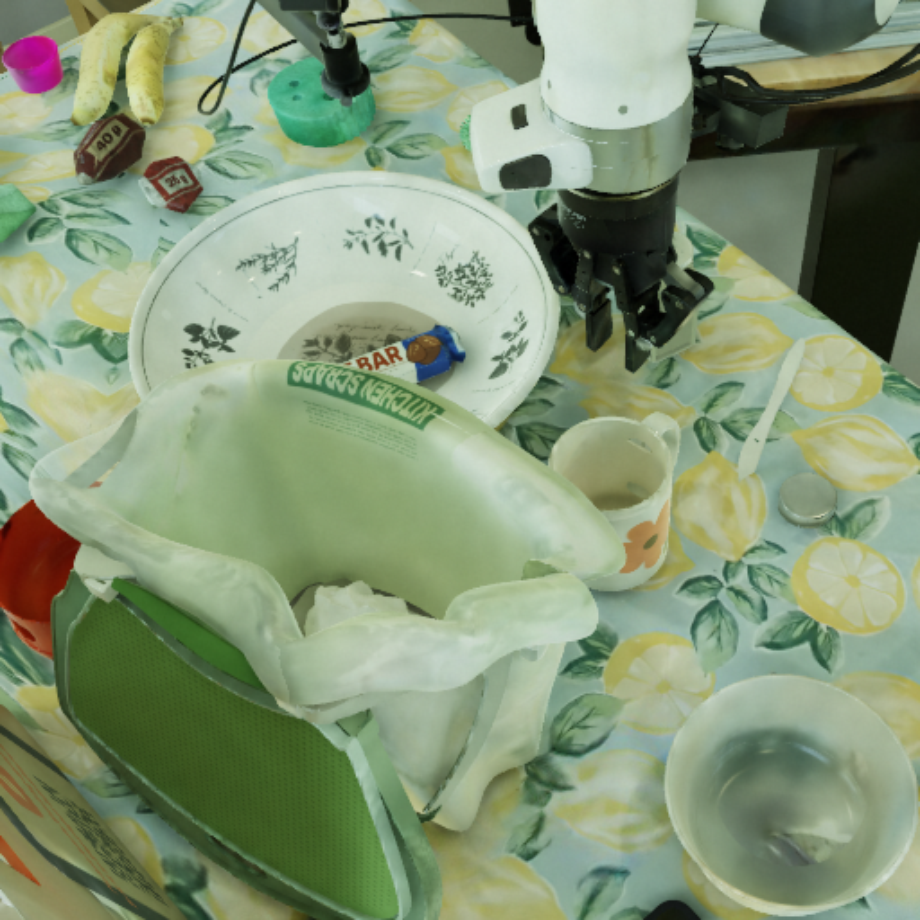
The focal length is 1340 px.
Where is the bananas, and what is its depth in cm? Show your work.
Position in the image: (103, 85)
Opposite edges: (81, 64), (163, 77)
Size in the image = √((163 − 81)² + (77 − 64)²) = 83 px
True size ≈ 8.1 cm
Depth = focal length × true size ÷ size in the image = 1340 × 8.1 ÷ 83 = 130.8 cm
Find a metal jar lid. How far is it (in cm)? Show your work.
Position in the image: (805, 500)
Opposite edges: (778, 500), (836, 500)
Size in the image = 836 − 778 = 58 px
True size ≈ 4.1 cm
Depth = focal length × true size ÷ size in the image = 1340 × 4.1 ÷ 58 = 94.7 cm
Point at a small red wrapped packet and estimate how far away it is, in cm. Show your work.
Position in the image: (169, 187)
Opposite edges: (147, 168), (195, 200)
Size in the image = √((195 − 147)² + (200 − 168)²) = 58 px
True size ≈ 5.1 cm
Depth = focal length × true size ÷ size in the image = 1340 × 5.1 ÷ 58 = 117.8 cm
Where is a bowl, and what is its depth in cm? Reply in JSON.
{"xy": [832, 793], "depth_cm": 84.0}
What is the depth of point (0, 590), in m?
0.946
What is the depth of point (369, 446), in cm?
83.2
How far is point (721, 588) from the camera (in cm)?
94.2
